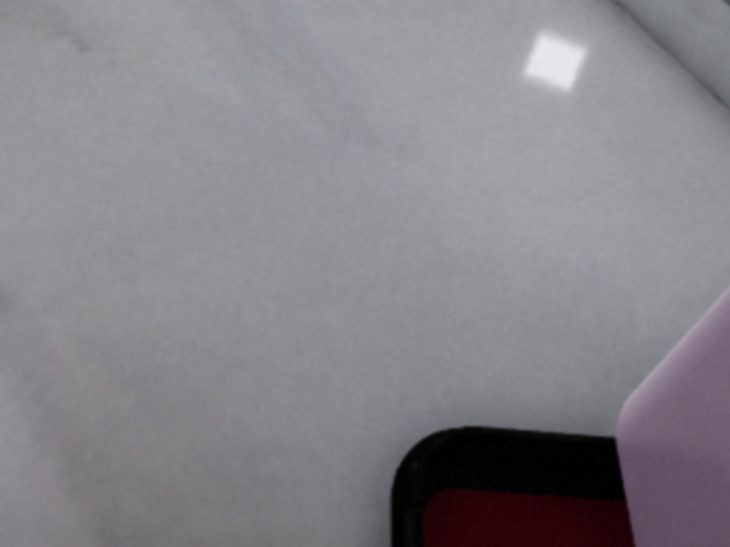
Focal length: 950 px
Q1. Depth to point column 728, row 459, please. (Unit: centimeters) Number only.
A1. 12.7

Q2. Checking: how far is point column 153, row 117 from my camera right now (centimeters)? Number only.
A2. 22.3

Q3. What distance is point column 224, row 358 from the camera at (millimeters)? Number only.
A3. 192

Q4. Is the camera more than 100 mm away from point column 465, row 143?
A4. Yes.

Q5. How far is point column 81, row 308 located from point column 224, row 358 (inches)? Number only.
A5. 1.2

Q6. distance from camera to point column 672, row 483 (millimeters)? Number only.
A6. 141

